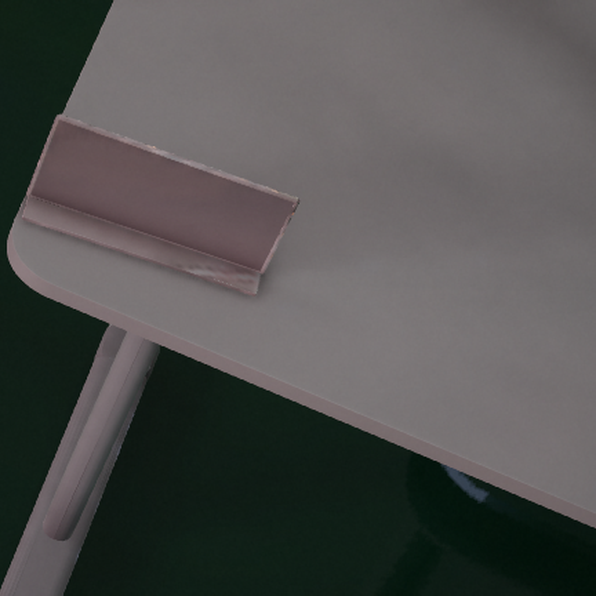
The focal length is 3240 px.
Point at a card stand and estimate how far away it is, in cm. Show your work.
Pixel: (222, 215)
Endpoints: (37, 165), (275, 249)
Size in pixels = sqrt((275 - 37)^2 + (249 - 165)^2) = 252 px
Real size ≈ 20.5 cm
Distance = focal length * real size / size in pixels = 3240 * 20.5 / 252 = 263.6 cm
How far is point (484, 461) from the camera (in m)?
2.609
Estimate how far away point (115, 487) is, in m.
3.366
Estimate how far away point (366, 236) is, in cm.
272.6
